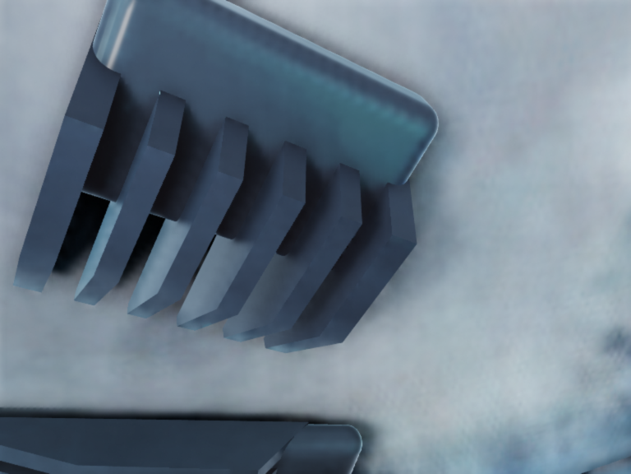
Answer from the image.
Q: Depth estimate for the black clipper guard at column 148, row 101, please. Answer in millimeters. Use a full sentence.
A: The estimated depth of the black clipper guard at column 148, row 101 from the camera is 57 mm.
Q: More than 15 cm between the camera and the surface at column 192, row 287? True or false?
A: False
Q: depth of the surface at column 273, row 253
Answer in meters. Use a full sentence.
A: In this image, the depth of the surface at column 273, row 253 is roughly 0.06 m.
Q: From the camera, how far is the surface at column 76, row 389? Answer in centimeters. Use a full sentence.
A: From where the picture was taken, the surface at column 76, row 389 is about 9 cm away.
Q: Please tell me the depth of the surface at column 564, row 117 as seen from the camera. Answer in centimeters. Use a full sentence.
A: From the viewpoint of this photo, the surface at column 564, row 117 is 8 cm away.
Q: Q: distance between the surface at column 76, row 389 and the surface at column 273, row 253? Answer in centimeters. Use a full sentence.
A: The vector from the surface at column 76, row 389 to the surface at column 273, row 253 has a length of 4 cm.
